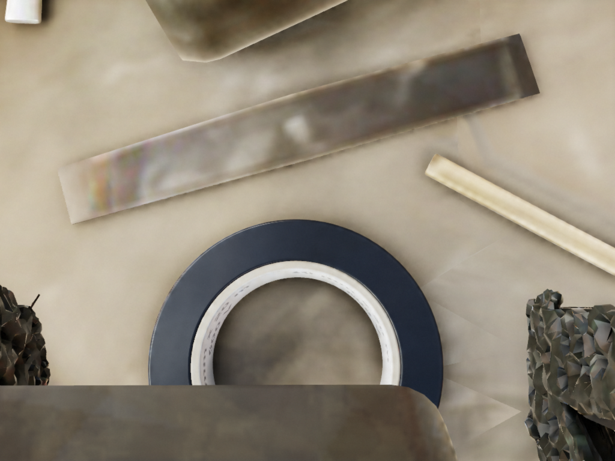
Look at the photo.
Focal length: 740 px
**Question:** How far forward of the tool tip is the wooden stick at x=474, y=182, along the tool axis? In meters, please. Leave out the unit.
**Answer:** 0.055

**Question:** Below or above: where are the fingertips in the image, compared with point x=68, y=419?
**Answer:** above

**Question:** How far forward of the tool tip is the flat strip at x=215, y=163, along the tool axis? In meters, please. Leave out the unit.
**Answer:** 0.058

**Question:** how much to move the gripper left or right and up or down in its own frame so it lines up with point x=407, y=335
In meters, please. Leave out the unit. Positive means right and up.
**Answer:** [0.023, -0.010]

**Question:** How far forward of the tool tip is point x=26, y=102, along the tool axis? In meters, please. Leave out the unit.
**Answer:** 0.067

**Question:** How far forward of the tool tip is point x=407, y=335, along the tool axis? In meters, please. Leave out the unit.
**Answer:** 0.027

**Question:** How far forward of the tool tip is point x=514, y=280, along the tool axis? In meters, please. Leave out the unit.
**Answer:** 0.049

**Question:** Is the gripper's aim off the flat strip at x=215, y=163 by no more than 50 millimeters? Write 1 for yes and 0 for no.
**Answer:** 1

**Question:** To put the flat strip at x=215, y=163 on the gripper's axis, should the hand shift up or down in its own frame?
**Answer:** up

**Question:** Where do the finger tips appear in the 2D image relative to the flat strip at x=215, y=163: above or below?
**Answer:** below

